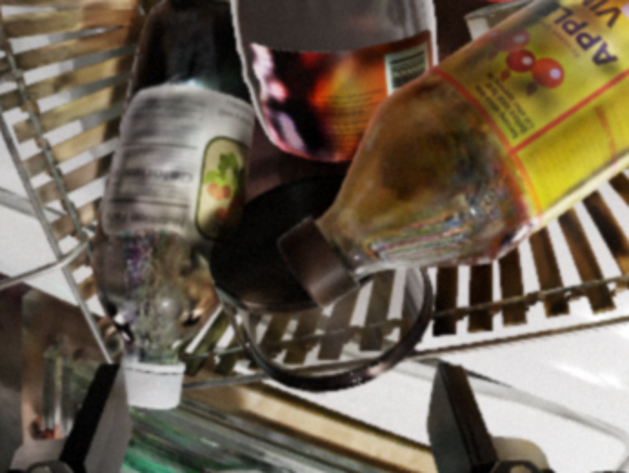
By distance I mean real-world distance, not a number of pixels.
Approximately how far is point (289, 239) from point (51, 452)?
0.117 meters

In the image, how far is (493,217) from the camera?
0.202 meters

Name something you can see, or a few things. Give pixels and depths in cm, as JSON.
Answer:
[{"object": "bottle", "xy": [144, 286], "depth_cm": 27.2}]

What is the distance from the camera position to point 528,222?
0.210 metres

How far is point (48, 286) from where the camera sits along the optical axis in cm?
52.0

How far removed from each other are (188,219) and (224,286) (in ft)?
0.108

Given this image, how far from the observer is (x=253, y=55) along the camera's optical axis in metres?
0.258

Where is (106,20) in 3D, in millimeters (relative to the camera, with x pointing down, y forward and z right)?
(-113, 318, -106)

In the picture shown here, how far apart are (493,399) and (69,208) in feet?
0.916

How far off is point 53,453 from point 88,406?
1.4 cm

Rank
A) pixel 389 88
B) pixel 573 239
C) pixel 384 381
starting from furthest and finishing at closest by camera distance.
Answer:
pixel 384 381, pixel 573 239, pixel 389 88

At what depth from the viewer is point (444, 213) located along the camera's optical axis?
0.203 m

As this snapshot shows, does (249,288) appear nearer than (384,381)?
Yes

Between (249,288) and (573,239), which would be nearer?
(249,288)

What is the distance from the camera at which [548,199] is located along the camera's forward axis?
0.675 ft

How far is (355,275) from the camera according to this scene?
22.7 centimetres

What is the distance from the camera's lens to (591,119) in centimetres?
19.6

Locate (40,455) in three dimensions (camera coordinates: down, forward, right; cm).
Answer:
(4.6, 12.7, -5.8)
